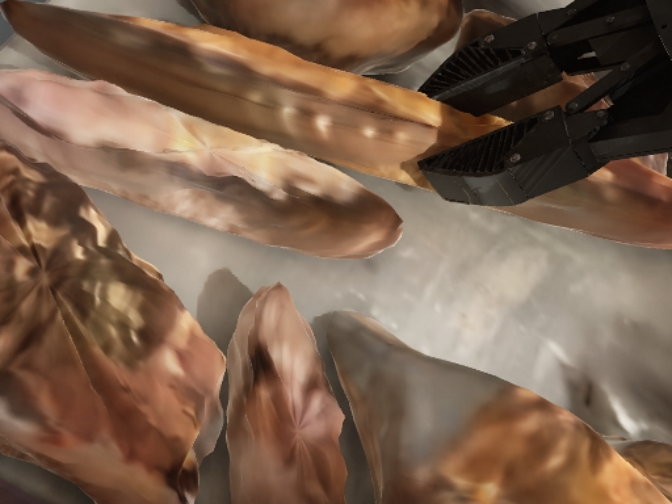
Given the cut rib at column 326, row 209 and the point at column 377, row 45, the farther one from the lens is the point at column 377, row 45.
The difference in camera distance, the point at column 650, row 316 minus the point at column 215, row 378, is 184 millimetres.
The z-distance from the camera to the point at column 645, row 8 is 484 millimetres.
The Euclidean distance from the cut rib at column 326, row 209 to the point at column 215, row 378 measures 101 millimetres.
By my estimate, the point at column 151, row 389 is 374 millimetres from the camera.
